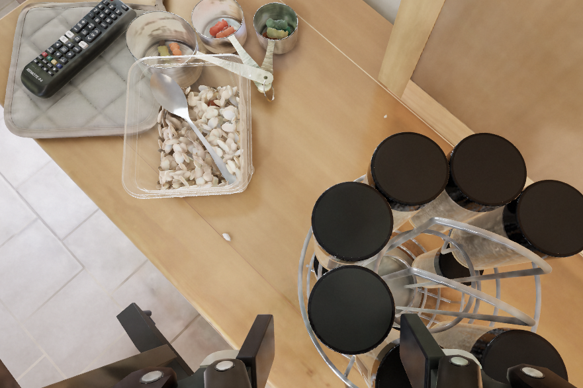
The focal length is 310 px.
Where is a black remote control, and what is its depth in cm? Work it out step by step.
Location: (94, 26)
Opposite edges: (28, 90), (127, 5)
Size in the image = √((127 − 28)² + (90 − 5)²) = 130 px
True size ≈ 17.0 cm
Distance from the camera = focal length × true size / size in the image = 310 × 17.0 / 130 = 40.5 cm
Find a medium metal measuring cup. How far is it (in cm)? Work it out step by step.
Location: (210, 10)
Opposite edges: (202, 43), (246, 29)
Size in the image = √((246 − 202)² + (43 − 29)²) = 46 px
True size ≈ 6.4 cm
Distance from the camera = focal length × true size / size in the image = 310 × 6.4 / 46 = 43.1 cm
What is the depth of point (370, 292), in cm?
15.6
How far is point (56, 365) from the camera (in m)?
1.180
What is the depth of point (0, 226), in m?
1.272
